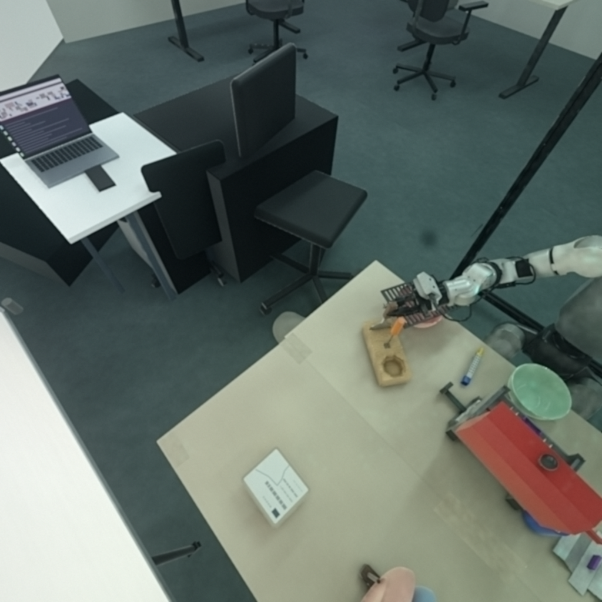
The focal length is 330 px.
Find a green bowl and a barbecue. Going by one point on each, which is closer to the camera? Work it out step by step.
Green bowl: at (553, 396), depth ≈ 79.5 cm
Barbecue: at (544, 489), depth ≈ 50.1 cm
Comparison: 50.1 < 79.5
Answer: barbecue
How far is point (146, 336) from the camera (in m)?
1.721
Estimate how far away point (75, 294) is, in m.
1.848
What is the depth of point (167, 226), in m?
1.457
